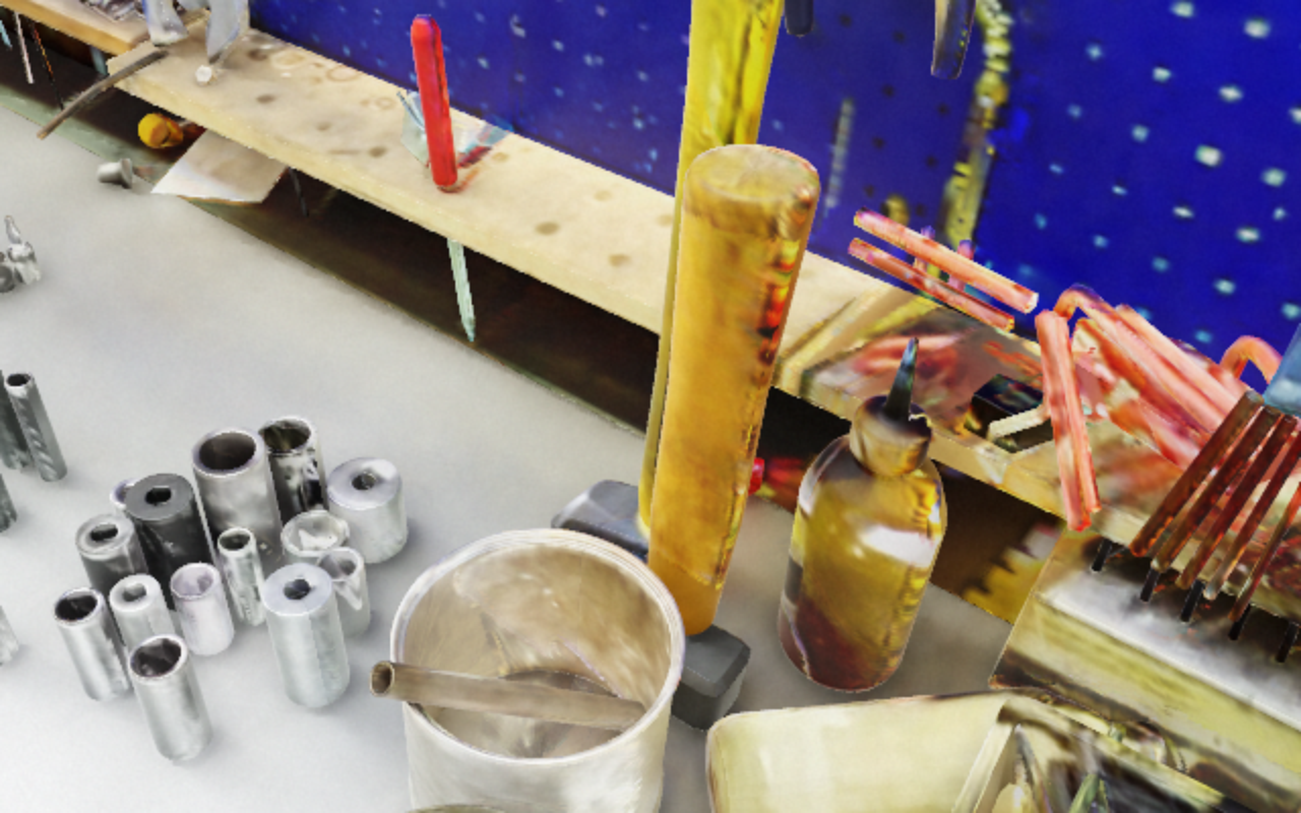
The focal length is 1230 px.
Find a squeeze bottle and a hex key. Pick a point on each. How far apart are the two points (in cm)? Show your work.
Squeeze bottle: pixel (873, 602), depth ~ 48.7 cm
Hex key: pixel (66, 110), depth ~ 67.4 cm
Difference in the image plane ~ 47.4 cm
Depth difference = 67.4 - 48.7 = 18.7 cm
Total distance = sqrt(difference in the image plane**2 + depth difference**2) = sqrt(47.4**2 + 18.7**2) = 51.0 cm
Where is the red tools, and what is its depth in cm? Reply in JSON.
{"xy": [1151, 389], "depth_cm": 43.8}
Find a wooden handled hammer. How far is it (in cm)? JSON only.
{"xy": [730, 273], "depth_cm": 37.9}
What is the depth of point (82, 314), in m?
0.70
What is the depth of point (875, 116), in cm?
53.9
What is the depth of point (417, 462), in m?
0.63
